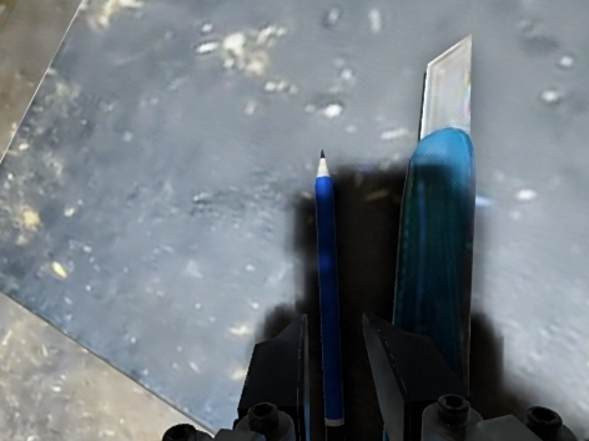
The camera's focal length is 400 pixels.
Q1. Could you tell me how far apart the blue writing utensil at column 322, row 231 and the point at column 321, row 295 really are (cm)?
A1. 2.6 centimetres

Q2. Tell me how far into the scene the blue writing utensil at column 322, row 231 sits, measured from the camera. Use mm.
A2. 159 millimetres

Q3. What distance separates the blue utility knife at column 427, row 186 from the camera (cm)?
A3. 14.5 centimetres

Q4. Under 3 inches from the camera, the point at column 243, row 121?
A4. No

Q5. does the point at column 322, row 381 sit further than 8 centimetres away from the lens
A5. Yes

